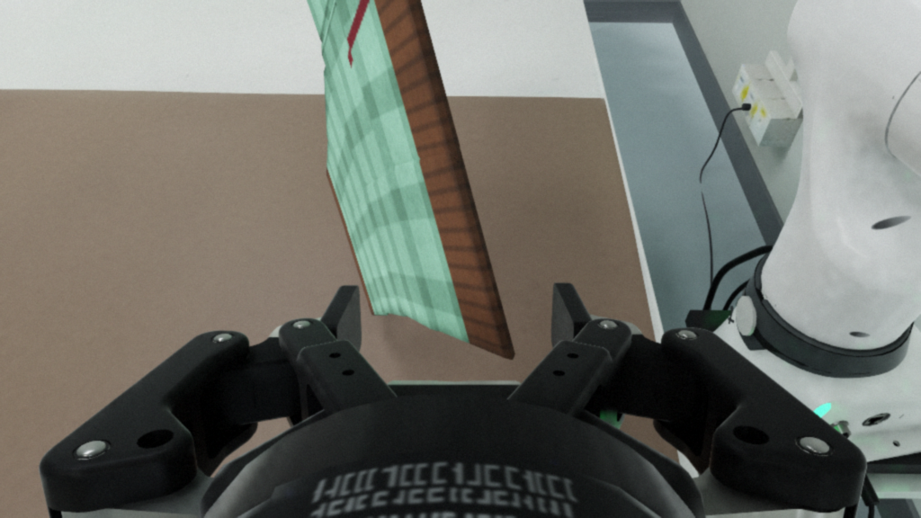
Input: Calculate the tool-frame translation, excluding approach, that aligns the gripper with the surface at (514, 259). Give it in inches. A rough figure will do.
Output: Right: 2 inches / down: 4 inches.
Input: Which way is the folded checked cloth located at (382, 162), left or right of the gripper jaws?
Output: Left.
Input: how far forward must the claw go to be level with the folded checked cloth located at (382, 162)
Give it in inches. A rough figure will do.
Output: Approx. 3 inches.
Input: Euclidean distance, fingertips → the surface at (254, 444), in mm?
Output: Approx. 316 millimeters.
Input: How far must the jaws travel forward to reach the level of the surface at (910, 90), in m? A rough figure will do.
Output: Approx. 0.16 meters.
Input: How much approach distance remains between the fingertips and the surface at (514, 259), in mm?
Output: Approx. 362 millimeters.
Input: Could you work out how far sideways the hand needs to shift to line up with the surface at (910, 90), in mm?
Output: Right: 251 millimeters.
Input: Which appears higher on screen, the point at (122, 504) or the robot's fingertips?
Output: The robot's fingertips.
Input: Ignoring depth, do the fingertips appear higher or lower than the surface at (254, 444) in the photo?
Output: Higher.
